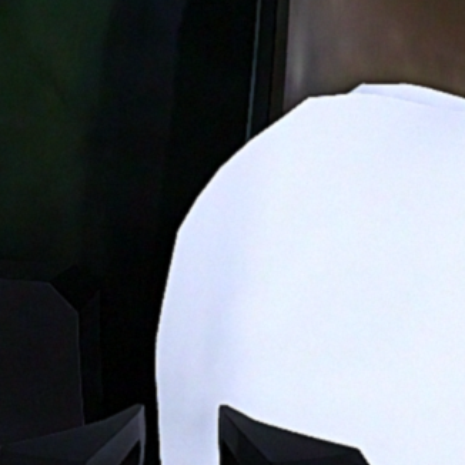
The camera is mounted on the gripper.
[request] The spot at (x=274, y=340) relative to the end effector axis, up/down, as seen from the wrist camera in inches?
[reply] 1 inch up.
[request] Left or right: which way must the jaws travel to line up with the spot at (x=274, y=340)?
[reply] Right.
